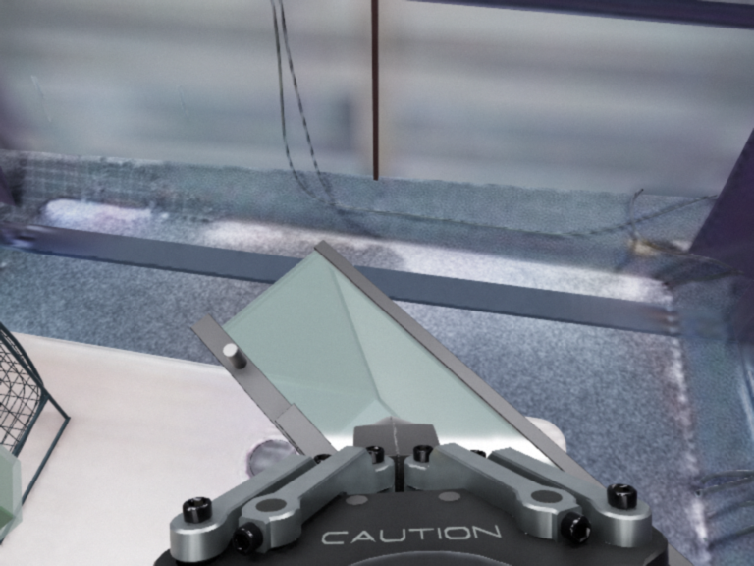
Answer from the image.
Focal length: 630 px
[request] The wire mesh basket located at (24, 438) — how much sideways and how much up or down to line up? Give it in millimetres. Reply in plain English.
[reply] 284 mm left and 94 mm down, roughly.
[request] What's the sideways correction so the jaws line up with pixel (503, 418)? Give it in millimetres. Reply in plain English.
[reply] 44 mm right, roughly.
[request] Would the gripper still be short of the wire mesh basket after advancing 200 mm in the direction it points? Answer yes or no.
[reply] Yes.
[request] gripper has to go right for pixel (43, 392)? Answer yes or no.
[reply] No.
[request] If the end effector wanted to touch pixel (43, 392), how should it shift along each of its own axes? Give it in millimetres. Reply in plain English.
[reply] You'd move 278 mm left, 62 mm down and 292 mm forward.
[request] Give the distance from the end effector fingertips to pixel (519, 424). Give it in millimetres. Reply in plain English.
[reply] Around 50 mm, I'd say.
